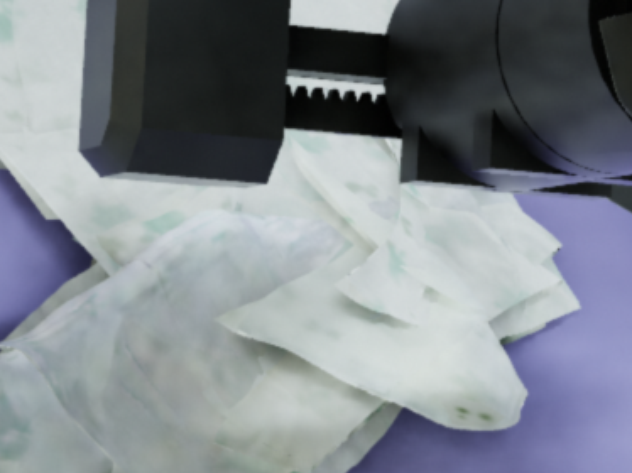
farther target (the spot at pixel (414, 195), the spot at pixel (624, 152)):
the spot at pixel (414, 195)
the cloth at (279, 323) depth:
0.974 metres
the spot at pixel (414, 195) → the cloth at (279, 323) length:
0.063 metres
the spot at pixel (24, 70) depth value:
1.000 metres
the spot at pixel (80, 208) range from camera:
0.981 metres
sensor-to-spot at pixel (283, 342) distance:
0.970 metres
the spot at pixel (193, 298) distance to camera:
0.966 metres
